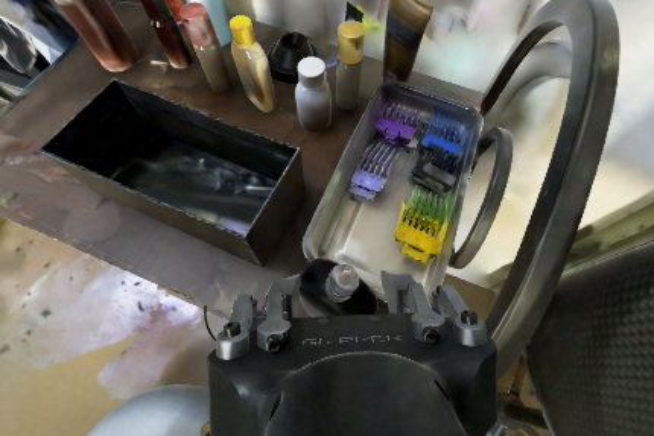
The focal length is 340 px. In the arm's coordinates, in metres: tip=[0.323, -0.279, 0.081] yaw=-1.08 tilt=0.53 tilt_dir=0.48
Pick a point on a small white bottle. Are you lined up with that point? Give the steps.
Small white bottle: at (307, 105)
Spot straight below the gripper: (339, 276)
Offset right in the image ~ -0.026 m
Offset up in the image ~ 0.223 m
Image right, in the arm's axes = (cos(yaw), sin(yaw)) = (cos(-1.08), sin(-1.08)) = (0.471, -0.882)
Image up, in the arm's axes = (-sin(yaw), cos(yaw)) = (0.882, 0.471)
Move = offset right * image right + offset up * image up = -0.026 * (0.471, -0.882) + 0.223 * (0.882, 0.471) = (0.184, 0.128) m
Target = tip + move = (0.323, -0.279) + (0.184, 0.128) = (0.507, -0.151) m
Distance to move = sqrt(0.184**2 + 0.128**2) = 0.224 m
Lined up (within 0.02 m)? 0.224 >= 0.02, so no
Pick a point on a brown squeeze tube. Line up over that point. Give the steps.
Brown squeeze tube: at (402, 8)
Spot straight below the gripper: (339, 276)
Offset right in the image ~ 0.086 m
Offset up in the image ~ 0.300 m
Image right, in the arm's axes = (cos(yaw), sin(yaw)) = (cos(-1.08), sin(-1.08)) = (0.471, -0.882)
Image up, in the arm's axes = (-sin(yaw), cos(yaw)) = (0.882, 0.471)
Move = offset right * image right + offset up * image up = 0.086 * (0.471, -0.882) + 0.300 * (0.882, 0.471) = (0.305, 0.065) m
Target = tip + move = (0.323, -0.279) + (0.305, 0.065) = (0.628, -0.214) m
Distance to move = sqrt(0.305**2 + 0.065**2) = 0.312 m
Lined up to begin with (within 0.02 m)? 0.312 >= 0.02, so no
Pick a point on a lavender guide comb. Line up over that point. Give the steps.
Lavender guide comb: at (365, 176)
Spot straight below the gripper: (339, 276)
Offset right in the image ~ 0.039 m
Offset up in the image ~ 0.137 m
Image right, in the arm's axes = (cos(yaw), sin(yaw)) = (cos(-1.08), sin(-1.08)) = (0.471, -0.882)
Image up, in the arm's axes = (-sin(yaw), cos(yaw)) = (0.882, 0.471)
Move = offset right * image right + offset up * image up = 0.039 * (0.471, -0.882) + 0.137 * (0.882, 0.471) = (0.139, 0.030) m
Target = tip + move = (0.323, -0.279) + (0.139, 0.030) = (0.462, -0.249) m
Distance to move = sqrt(0.139**2 + 0.030**2) = 0.142 m
Lined up to begin with (within 0.02 m)? 0.142 >= 0.02, so no
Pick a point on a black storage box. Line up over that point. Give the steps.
Black storage box: at (184, 152)
Spot straight below the gripper: (339, 276)
Offset right in the image ~ -0.184 m
Offset up in the image ~ 0.194 m
Image right, in the arm's axes = (cos(yaw), sin(yaw)) = (cos(-1.08), sin(-1.08)) = (0.471, -0.882)
Image up, in the arm's axes = (-sin(yaw), cos(yaw)) = (0.882, 0.471)
Move = offset right * image right + offset up * image up = -0.184 * (0.471, -0.882) + 0.194 * (0.882, 0.471) = (0.084, 0.254) m
Target = tip + move = (0.323, -0.279) + (0.084, 0.254) = (0.407, -0.025) m
Distance to move = sqrt(0.084**2 + 0.254**2) = 0.268 m
Lined up to begin with (within 0.02 m)? 0.268 >= 0.02, so no
